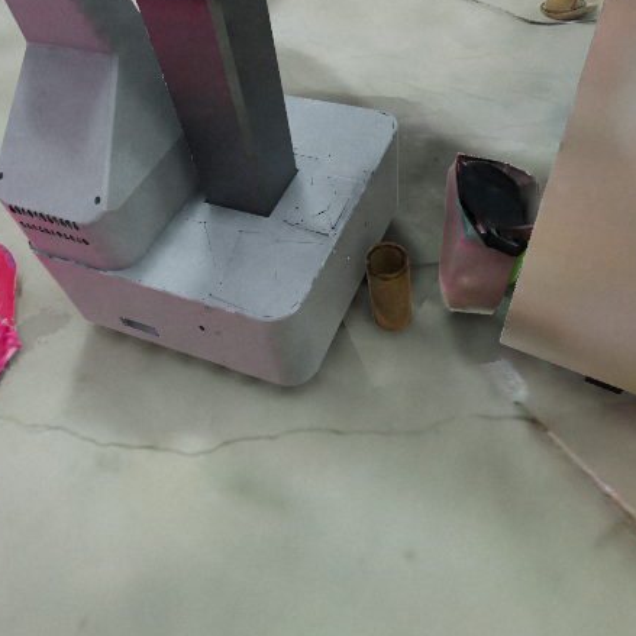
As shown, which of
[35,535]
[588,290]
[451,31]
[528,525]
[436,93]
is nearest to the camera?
[588,290]

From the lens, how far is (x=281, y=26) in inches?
69.61

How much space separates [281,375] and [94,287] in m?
0.341

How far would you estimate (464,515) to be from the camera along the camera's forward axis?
85.5 cm

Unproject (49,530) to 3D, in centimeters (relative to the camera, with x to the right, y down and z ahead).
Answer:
(-42.7, 34.0, 91.4)

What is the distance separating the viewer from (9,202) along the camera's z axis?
86.2 cm

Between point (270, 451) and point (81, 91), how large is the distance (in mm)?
611

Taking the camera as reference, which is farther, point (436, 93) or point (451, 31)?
point (451, 31)

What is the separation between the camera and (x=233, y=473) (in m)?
0.937

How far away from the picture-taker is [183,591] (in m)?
0.836

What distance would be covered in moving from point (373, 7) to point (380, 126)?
0.953m

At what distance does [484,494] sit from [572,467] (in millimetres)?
146

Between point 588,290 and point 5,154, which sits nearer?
point 588,290

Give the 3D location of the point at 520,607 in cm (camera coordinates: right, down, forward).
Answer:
(27.8, 39.8, 77.2)

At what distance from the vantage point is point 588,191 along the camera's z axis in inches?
24.02

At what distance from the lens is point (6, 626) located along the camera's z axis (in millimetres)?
835

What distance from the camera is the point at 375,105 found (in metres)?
1.485
